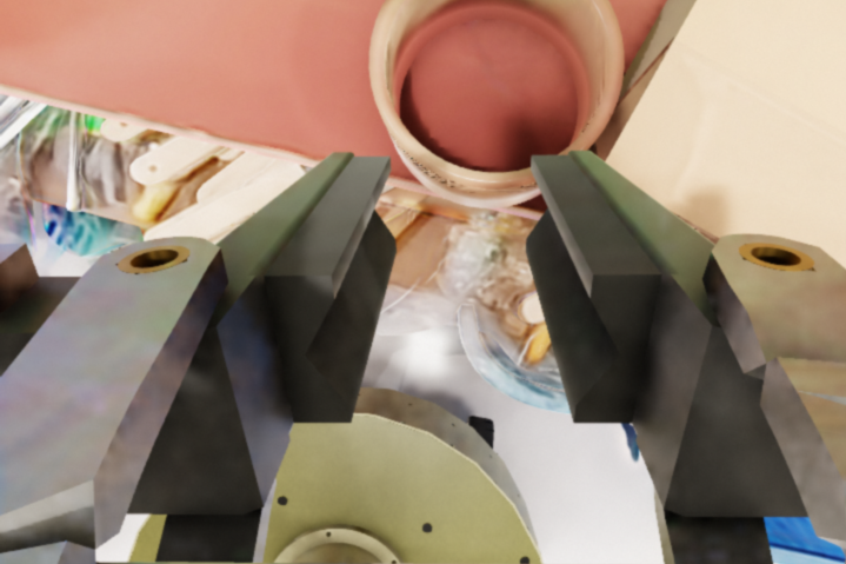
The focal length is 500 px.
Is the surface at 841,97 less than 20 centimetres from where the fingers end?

yes

